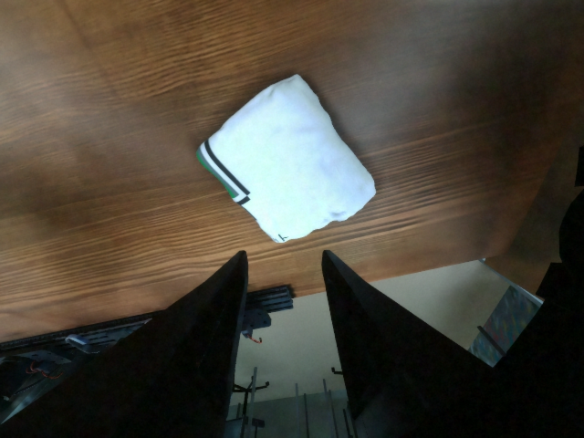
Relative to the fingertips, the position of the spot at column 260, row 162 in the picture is higher.
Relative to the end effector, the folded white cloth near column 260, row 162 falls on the left.
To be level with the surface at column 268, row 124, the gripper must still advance 5.2 inches.
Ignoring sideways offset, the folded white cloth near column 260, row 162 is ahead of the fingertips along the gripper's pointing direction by 5.0 inches.
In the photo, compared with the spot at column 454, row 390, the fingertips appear higher.
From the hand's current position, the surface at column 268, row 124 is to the left.
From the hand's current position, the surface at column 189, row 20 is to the left.
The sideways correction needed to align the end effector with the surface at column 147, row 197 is 7.9 inches to the left.
